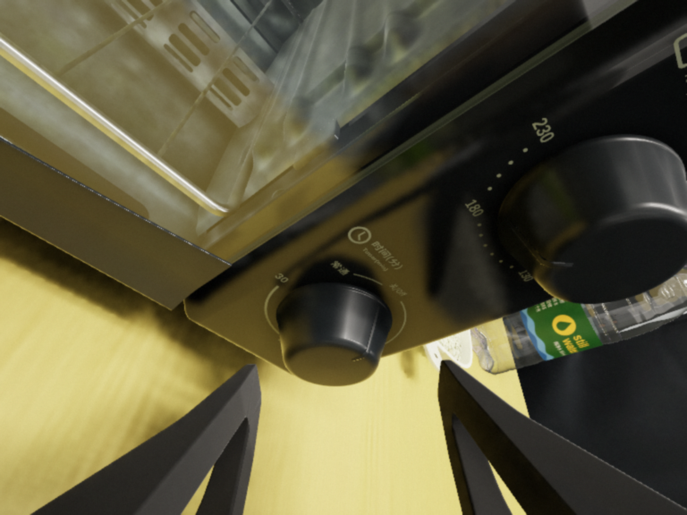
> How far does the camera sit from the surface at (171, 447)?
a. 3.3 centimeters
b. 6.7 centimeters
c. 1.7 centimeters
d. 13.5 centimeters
b.
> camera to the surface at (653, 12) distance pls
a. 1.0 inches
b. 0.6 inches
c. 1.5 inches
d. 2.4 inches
d.
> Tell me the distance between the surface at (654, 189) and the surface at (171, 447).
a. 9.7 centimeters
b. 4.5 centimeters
a.
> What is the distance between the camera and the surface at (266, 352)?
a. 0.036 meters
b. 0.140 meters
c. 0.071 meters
b.
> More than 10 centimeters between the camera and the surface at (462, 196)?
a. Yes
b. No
b.
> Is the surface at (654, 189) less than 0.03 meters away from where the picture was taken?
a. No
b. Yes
a.
